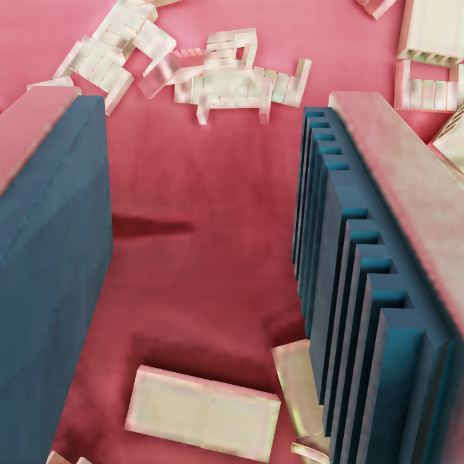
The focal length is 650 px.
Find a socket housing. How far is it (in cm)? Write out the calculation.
Pixel: (228, 410)
Edge pixels: (131, 396), (275, 429)
Span in pixels = sqrt((275 - 131)^2 + (429 - 396)^2) = 148 px
Real span ≈ 2.4 cm
Depth = focal length * real span / span in pixels = 650 * 2.4 / 148 = 10.5 cm
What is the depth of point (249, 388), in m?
0.110
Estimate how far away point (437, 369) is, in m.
0.036
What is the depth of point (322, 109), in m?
0.075
